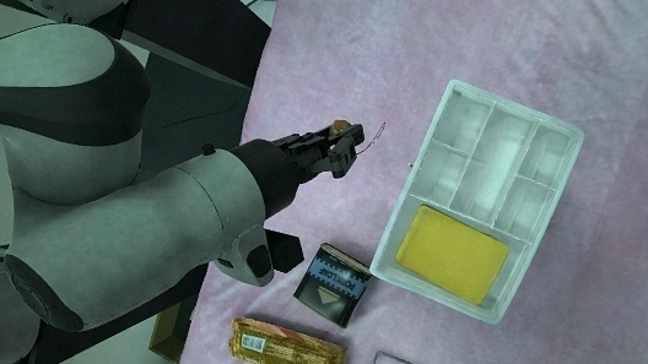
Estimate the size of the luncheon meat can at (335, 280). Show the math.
Actual span ≈ 9.9 cm
Edge pixels: (317, 314), (350, 256)
Apparent span = √((350 - 317)² + (314 - 256)²) = 67 px
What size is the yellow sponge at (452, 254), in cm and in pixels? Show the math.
Actual span ≈ 9.5 cm
Edge pixels: (407, 231), (495, 276)
Apparent span = √((495 - 407)² + (276 - 231)²) = 99 px
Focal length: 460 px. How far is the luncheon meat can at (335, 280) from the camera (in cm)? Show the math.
Depth = focal length · actual span / apparent span = 460 · 9.9 / 67 = 68.0 cm
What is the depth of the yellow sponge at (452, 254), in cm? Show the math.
Depth = focal length · actual span / apparent span = 460 · 9.5 / 99 = 44.1 cm
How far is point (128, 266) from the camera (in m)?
0.321
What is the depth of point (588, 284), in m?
0.648
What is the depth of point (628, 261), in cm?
63.7
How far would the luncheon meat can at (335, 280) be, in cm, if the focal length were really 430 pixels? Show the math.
Depth = focal length · actual span / apparent span = 430 · 9.9 / 67 = 63.5 cm
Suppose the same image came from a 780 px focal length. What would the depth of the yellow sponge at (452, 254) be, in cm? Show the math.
Depth = focal length · actual span / apparent span = 780 · 9.5 / 99 = 74.8 cm
